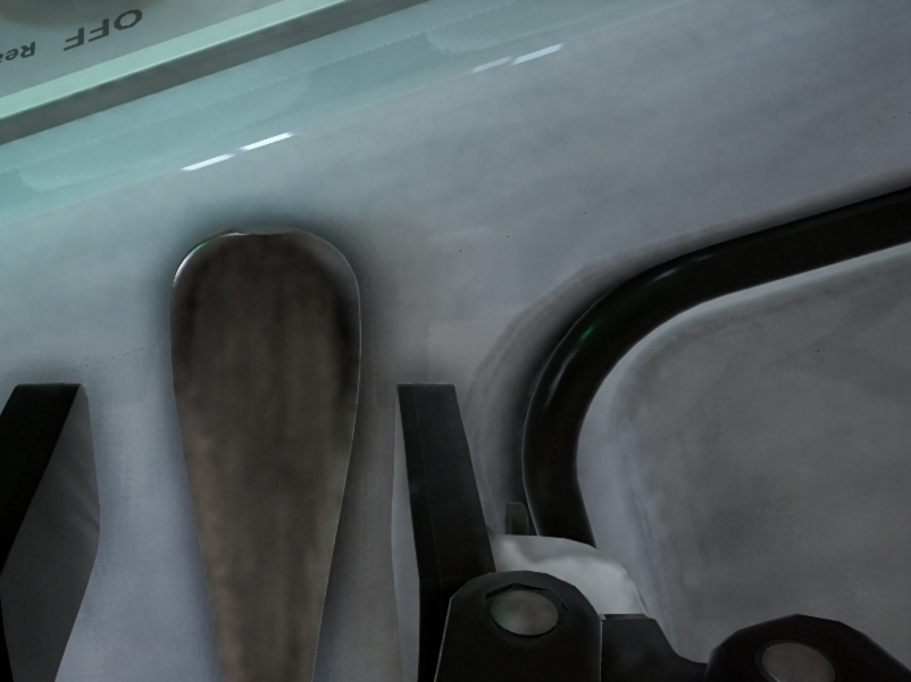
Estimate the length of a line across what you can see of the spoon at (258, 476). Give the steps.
Actual span ≈ 2.0 cm
Endpoints: (187, 476), (346, 476)
Span in pixels = 346 - 187 = 159 px
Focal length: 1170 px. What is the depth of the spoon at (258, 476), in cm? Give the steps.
Depth = focal length · actual span / span in pixels = 1170 · 2.0 / 159 = 14.7 cm
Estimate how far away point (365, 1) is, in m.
0.149
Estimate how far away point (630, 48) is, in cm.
13.1
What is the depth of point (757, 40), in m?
0.129
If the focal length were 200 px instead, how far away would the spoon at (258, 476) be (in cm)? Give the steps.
Depth = focal length · actual span / span in pixels = 200 · 2.0 / 159 = 2.5 cm
